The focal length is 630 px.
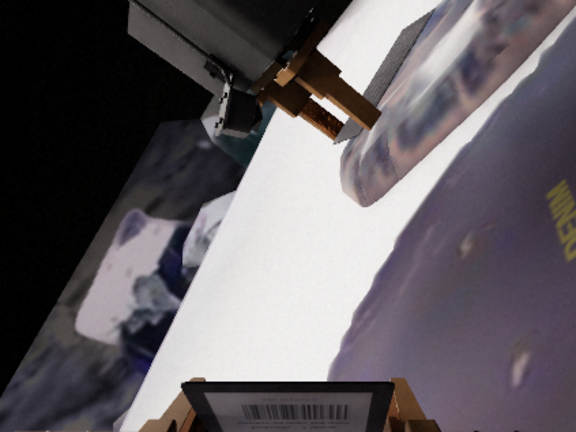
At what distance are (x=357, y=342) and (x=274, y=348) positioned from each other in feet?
0.753

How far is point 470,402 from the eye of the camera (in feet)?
1.071

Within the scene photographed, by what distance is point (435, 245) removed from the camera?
1.568 feet

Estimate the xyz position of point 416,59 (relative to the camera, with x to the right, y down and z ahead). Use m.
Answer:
(0.151, -0.185, 0.734)

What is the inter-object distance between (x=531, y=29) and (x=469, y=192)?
0.196 metres

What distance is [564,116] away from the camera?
0.423m

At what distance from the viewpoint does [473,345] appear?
13.98 inches

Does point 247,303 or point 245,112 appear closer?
point 245,112

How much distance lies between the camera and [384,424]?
0.166 m

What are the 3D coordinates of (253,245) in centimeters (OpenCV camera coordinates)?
(-6.3, 5.6, 118.9)

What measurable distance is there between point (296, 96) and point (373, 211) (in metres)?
0.287

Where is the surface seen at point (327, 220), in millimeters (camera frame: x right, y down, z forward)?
(53, 5, 845)

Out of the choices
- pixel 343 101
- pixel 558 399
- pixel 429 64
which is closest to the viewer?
pixel 558 399

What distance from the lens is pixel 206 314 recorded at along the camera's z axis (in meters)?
1.184

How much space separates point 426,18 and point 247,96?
0.132 meters

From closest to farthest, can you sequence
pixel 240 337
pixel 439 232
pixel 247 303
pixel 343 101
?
pixel 343 101 → pixel 439 232 → pixel 240 337 → pixel 247 303

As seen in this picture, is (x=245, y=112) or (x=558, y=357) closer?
(x=558, y=357)

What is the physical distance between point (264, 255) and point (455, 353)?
701 mm

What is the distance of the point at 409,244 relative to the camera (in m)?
0.524

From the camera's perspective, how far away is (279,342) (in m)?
0.703

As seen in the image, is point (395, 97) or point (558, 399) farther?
point (395, 97)

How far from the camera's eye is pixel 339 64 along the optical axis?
1738 millimetres

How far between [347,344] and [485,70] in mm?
292
